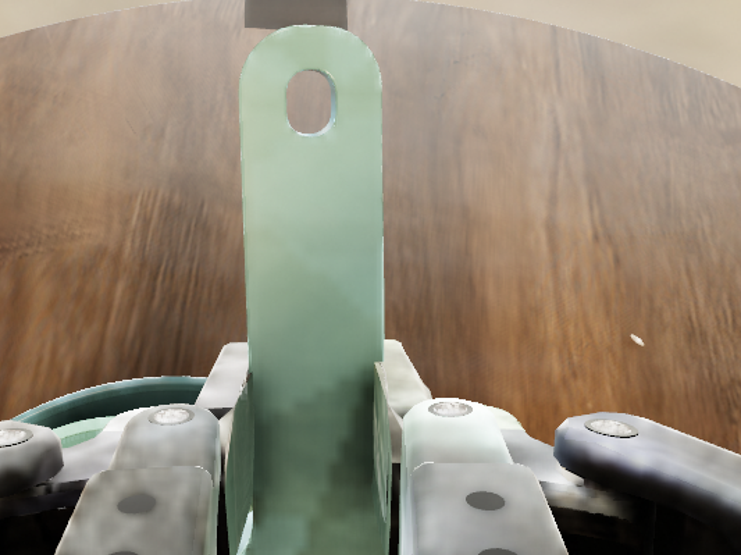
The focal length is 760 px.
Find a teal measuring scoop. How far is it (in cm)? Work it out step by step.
Position in the image: (326, 256)
Opposite edges: (246, 290), (383, 290)
Span in pixels = 383 - 246 = 137 px
Physical span: about 2.2 cm
Distance from the camera = focal length * physical span / span in pixels = 760 * 2.2 / 137 = 12.2 cm
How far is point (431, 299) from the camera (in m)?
0.30
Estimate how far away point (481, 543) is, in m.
0.06
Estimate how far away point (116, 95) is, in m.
0.35
